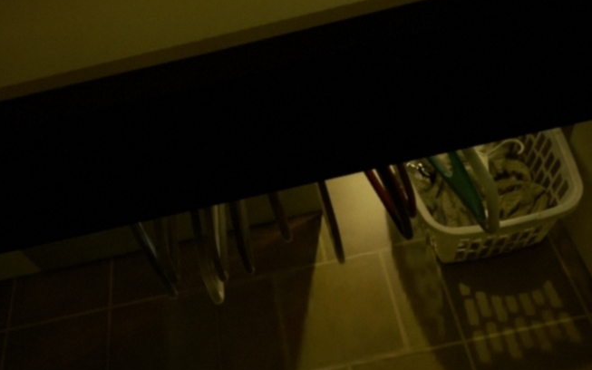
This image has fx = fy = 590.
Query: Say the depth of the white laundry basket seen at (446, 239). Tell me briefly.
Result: 144.7 cm.
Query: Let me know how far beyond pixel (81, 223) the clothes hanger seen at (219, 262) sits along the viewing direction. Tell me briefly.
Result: The gap is 9.1 cm.
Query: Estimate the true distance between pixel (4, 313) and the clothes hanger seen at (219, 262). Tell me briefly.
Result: Just about 151.9 cm.
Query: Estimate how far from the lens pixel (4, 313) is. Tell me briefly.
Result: About 173.3 cm from the camera.
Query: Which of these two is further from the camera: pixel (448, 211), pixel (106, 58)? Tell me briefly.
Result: Pixel (448, 211) is the more distant one.
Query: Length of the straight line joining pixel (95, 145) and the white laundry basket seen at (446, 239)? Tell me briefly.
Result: I get 122.0 cm.
